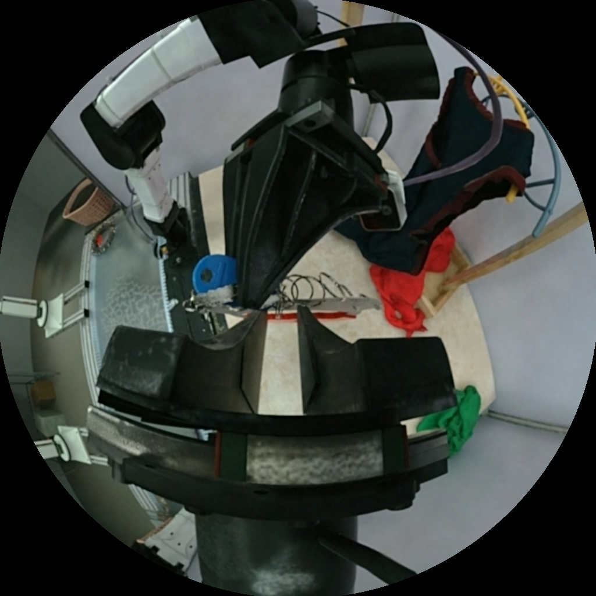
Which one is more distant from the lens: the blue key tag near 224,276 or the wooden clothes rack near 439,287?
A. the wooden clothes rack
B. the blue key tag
A.
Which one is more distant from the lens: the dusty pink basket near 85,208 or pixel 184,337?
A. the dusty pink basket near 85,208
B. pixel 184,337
A.
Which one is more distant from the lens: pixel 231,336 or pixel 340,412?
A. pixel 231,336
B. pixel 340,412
A.
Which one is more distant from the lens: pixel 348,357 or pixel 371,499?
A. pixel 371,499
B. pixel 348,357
B.
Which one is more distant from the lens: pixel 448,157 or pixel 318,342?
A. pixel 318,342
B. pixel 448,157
B.
